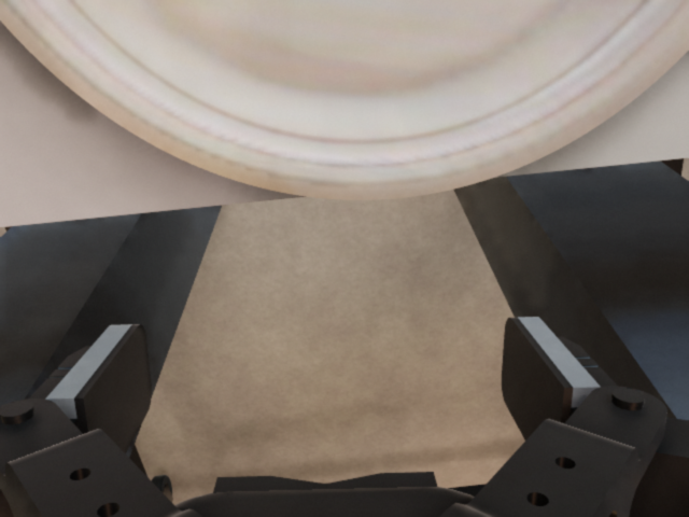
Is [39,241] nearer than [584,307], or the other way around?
[584,307]

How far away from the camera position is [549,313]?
49.5cm

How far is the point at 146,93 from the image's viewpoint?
0.555 ft

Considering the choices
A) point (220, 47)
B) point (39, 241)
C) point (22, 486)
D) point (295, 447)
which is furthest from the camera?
point (295, 447)

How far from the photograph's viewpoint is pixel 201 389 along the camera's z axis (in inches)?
47.04

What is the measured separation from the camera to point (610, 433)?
0.094 m

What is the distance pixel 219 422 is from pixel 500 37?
45.81 inches

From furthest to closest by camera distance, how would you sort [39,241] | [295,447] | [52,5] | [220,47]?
[295,447] → [39,241] → [220,47] → [52,5]

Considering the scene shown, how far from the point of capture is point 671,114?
19.8 cm

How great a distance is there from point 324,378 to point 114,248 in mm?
699

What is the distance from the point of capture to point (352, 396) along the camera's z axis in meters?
1.214

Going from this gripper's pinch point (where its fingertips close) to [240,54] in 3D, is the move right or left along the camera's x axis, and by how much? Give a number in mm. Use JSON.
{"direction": "left", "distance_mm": 27}

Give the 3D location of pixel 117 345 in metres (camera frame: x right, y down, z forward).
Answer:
(-0.048, 0.018, 0.129)

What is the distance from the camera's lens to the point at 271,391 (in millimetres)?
1202

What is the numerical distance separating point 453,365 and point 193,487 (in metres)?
0.623

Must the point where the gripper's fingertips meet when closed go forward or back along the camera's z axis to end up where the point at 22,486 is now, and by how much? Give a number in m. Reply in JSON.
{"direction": "back", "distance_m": 0.077}

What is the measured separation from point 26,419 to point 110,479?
32 millimetres

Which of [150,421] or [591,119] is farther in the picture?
[150,421]

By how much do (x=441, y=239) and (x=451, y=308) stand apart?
0.144 meters

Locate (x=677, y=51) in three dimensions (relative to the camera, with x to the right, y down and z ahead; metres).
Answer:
(0.090, -0.056, 0.166)

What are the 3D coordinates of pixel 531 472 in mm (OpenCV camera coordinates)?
(23, 27, 77)

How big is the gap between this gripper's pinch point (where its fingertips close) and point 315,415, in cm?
112.1

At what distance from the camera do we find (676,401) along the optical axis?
0.309 metres

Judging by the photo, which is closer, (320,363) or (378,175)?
(378,175)

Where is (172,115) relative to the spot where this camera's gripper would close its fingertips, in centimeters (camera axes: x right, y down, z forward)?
(-4.3, -6.2, 1.8)

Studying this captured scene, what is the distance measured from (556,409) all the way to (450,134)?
94 mm

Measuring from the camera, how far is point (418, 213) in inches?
40.44
